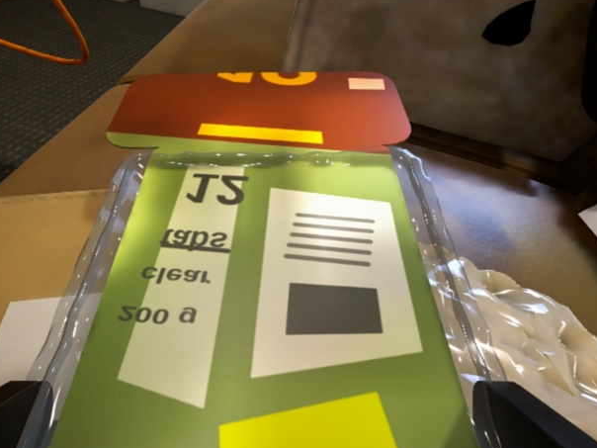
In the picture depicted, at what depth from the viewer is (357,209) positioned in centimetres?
8.4

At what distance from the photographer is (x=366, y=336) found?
64 mm

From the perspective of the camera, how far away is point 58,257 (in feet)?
0.369

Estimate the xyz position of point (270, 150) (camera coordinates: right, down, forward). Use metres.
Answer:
(-0.008, -0.021, 0.096)

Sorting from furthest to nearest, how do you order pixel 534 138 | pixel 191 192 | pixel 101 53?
pixel 101 53 → pixel 534 138 → pixel 191 192

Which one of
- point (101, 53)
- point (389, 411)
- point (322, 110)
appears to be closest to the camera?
point (389, 411)

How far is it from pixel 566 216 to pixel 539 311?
198mm

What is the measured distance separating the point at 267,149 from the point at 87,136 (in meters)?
0.208

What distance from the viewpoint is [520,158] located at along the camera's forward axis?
35.8 cm

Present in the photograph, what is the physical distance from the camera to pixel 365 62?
0.960 ft

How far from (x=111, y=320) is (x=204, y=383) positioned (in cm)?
2.3

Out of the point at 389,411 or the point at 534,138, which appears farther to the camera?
the point at 534,138

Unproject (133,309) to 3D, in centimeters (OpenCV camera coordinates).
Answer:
(-3.4, 1.7, 6.6)

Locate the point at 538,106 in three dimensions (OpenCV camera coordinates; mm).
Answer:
(221, -109, 313)

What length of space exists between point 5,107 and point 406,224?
1.324m

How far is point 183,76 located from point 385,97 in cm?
7.3

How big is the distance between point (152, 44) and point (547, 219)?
1599 mm

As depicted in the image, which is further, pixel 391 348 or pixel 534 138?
pixel 534 138

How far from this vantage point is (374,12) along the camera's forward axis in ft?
0.852

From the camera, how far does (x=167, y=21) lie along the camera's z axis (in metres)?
1.594

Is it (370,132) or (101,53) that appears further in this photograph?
(101,53)

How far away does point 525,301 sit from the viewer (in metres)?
0.154

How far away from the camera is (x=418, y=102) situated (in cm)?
31.9
